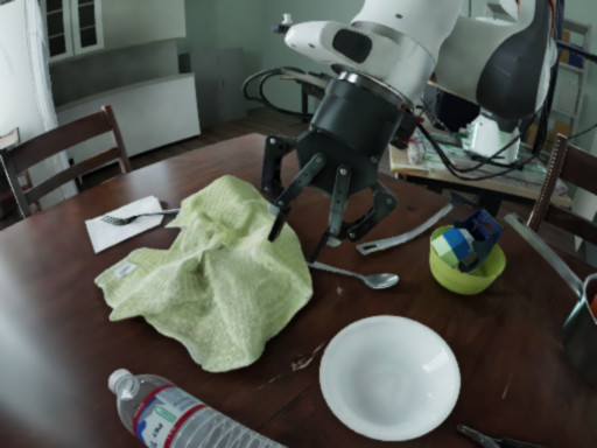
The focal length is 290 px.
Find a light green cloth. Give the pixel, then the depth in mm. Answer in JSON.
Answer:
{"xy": [238, 307], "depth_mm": 311}

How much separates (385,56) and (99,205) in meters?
0.670

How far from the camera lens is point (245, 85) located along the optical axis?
28.3cm

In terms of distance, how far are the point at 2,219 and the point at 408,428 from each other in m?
1.817

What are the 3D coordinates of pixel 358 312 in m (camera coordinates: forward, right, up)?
(0.339, 0.074, -0.108)

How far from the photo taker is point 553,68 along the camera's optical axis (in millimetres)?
598

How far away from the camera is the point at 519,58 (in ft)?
0.553

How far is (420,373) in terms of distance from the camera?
255 millimetres

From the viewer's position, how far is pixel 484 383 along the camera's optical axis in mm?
237

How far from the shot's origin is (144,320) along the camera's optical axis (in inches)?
12.58

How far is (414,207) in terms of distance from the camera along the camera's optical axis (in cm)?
55.1

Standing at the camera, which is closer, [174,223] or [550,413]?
[550,413]

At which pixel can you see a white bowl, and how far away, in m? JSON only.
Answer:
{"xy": [393, 355], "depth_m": 0.279}

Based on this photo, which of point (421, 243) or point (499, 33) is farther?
point (421, 243)

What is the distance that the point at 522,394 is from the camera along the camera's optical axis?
212 mm

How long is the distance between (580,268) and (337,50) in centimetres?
59.0

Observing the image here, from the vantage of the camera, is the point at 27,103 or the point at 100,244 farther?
the point at 27,103

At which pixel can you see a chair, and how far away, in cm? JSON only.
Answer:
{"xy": [37, 151], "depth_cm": 57.7}

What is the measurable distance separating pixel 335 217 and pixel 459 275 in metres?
0.193

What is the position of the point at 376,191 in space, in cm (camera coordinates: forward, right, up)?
(25.3, 7.0, 2.9)
